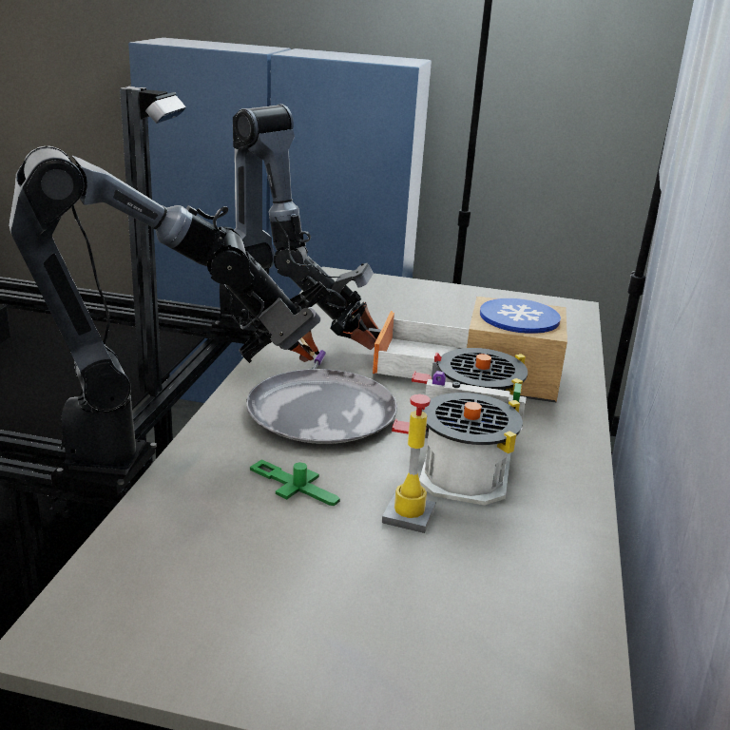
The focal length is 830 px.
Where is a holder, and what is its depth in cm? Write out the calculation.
Location: (400, 511)
Edges: (389, 501), (433, 512)
Span in the image = sqrt((433 - 389)^2 + (512 - 501)^2) = 45 px
Physical span ≈ 6.4 cm
Depth = focal length * physical span / span in the image = 830 * 6.4 / 45 = 118.0 cm
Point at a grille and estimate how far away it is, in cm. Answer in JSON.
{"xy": [470, 415], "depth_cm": 121.6}
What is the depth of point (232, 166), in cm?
259.9
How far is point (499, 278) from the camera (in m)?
2.813
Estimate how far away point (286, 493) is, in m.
1.201
